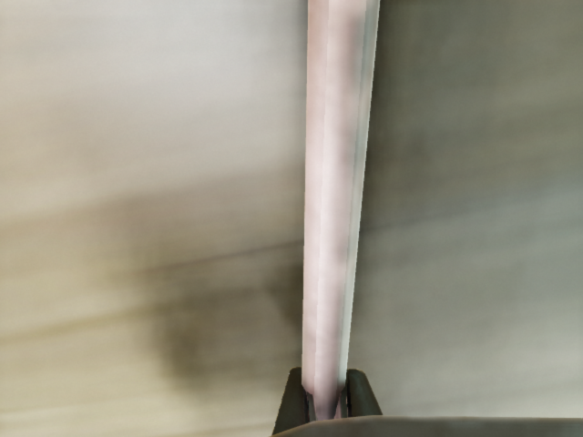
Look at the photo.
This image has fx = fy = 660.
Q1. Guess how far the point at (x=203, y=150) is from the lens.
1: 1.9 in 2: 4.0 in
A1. 2

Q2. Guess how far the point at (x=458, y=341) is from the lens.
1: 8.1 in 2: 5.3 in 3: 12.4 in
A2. 2

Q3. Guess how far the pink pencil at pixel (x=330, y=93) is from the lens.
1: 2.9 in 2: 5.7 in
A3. 1

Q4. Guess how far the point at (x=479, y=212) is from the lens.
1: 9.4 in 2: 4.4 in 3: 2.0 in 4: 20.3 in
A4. 2

